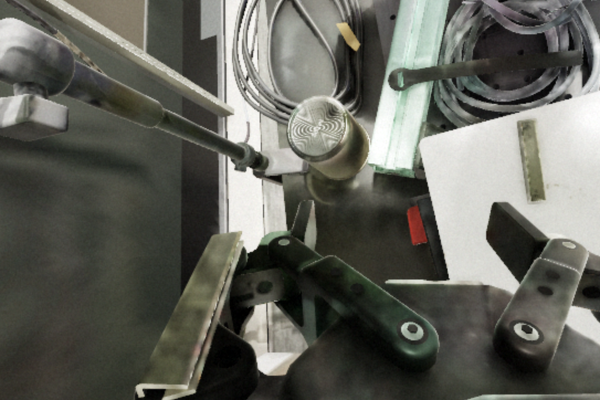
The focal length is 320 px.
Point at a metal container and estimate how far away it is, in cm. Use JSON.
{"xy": [307, 135], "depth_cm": 27.5}
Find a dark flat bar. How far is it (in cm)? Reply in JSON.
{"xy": [472, 67], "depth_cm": 25.6}
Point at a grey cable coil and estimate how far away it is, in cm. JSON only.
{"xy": [574, 12], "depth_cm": 26.2}
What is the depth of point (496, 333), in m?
0.072
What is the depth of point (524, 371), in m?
0.069
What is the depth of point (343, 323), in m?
0.082
